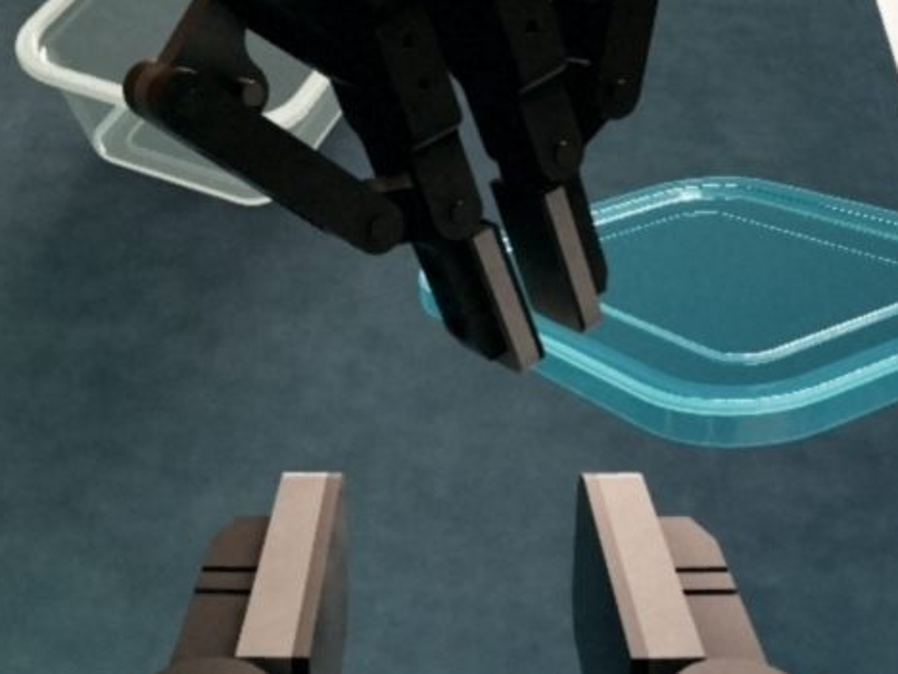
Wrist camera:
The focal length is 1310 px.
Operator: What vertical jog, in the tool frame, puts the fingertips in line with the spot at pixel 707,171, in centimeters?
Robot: Down by 5.9 cm.
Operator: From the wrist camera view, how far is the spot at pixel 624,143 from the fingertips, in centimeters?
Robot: 40.2 cm.
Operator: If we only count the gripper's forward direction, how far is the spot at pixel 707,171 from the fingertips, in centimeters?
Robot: 37.7 cm.
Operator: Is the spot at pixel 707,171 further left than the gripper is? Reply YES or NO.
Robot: NO.
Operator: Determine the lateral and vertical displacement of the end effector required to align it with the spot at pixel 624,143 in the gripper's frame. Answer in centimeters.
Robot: Right by 7.4 cm and down by 5.1 cm.
